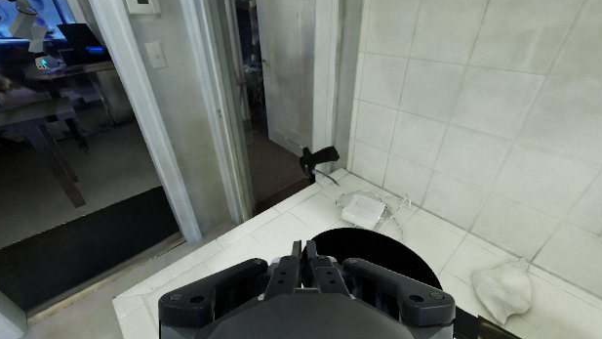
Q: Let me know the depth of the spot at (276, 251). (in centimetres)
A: 52.5 centimetres
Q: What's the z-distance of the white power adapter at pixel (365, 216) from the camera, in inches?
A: 22.3 inches
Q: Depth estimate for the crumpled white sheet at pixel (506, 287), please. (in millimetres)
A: 434 millimetres
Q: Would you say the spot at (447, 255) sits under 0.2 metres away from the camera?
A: no
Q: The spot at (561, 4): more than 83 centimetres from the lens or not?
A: no
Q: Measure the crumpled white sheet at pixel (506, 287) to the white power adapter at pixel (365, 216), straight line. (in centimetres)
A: 26.8 centimetres
